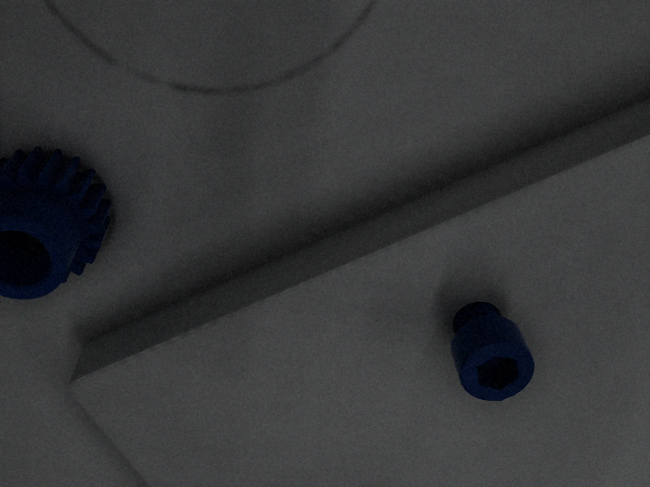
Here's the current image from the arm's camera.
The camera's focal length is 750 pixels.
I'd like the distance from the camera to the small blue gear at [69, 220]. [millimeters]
About 126 mm.
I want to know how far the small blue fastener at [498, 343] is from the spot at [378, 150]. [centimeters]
About 4.1 cm.
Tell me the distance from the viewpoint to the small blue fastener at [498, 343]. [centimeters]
About 12.4 cm.
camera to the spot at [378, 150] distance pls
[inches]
About 5.4 in.
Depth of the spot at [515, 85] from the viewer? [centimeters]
About 13.3 cm.
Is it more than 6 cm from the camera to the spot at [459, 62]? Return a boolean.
True
